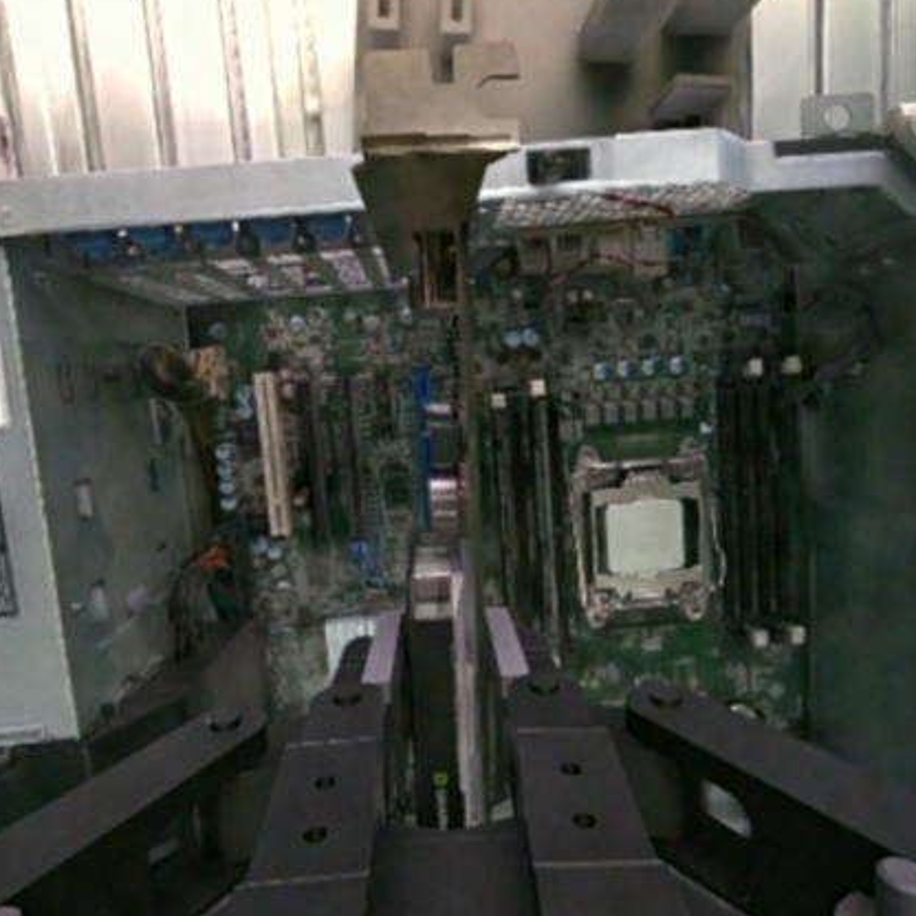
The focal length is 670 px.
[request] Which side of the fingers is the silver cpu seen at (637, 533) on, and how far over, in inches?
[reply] Right: 4 inches.
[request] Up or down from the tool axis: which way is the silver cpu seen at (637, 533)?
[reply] Down.
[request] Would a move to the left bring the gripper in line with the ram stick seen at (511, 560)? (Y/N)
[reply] N.
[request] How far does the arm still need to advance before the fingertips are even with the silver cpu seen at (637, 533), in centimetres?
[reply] 21 centimetres.
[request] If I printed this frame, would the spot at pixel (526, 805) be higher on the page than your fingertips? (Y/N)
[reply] N.
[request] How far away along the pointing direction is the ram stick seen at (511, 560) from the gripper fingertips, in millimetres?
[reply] 187 millimetres.
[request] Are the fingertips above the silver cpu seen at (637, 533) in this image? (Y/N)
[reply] N.
